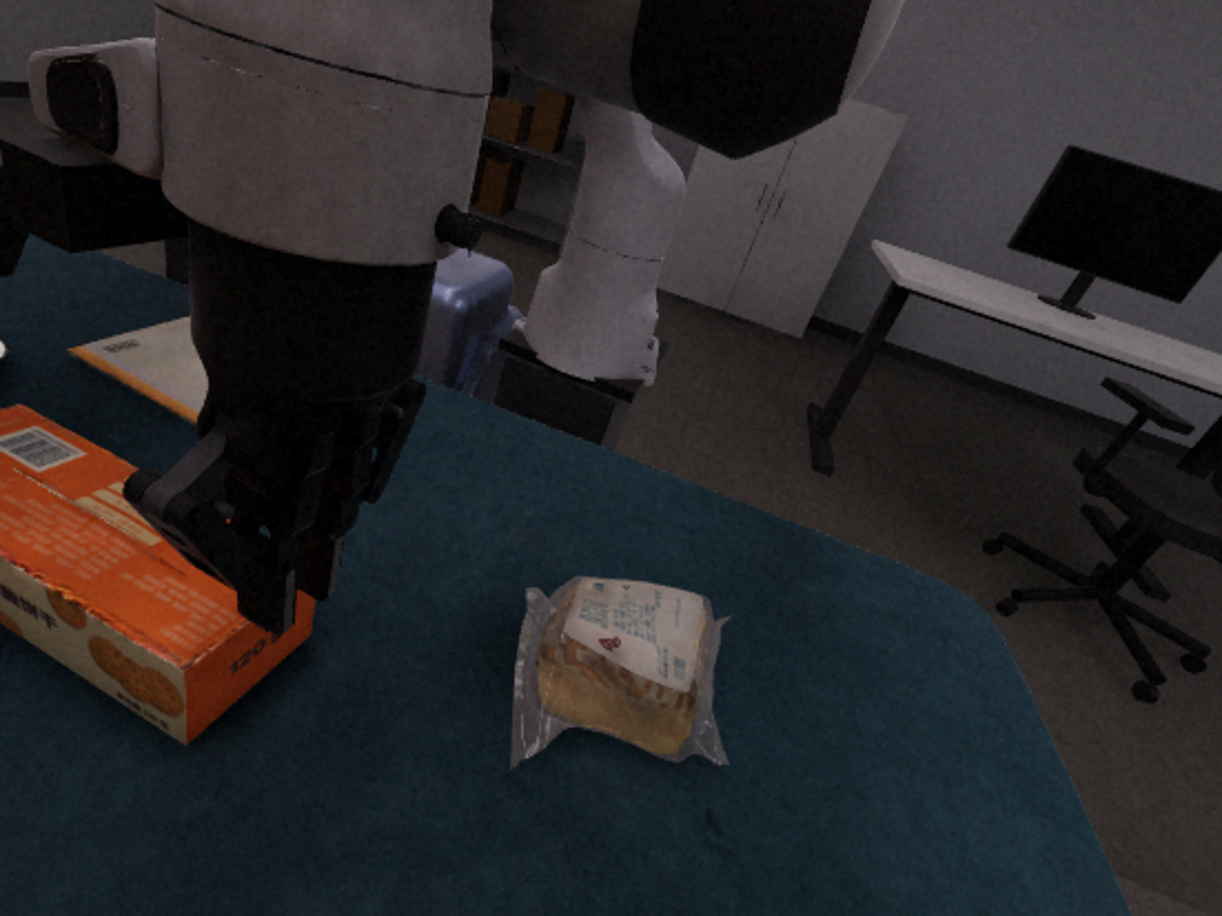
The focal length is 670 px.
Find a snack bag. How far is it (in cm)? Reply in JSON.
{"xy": [608, 650], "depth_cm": 35.7}
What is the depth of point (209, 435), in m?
0.215
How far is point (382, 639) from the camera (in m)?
0.393
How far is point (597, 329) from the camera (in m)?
0.744
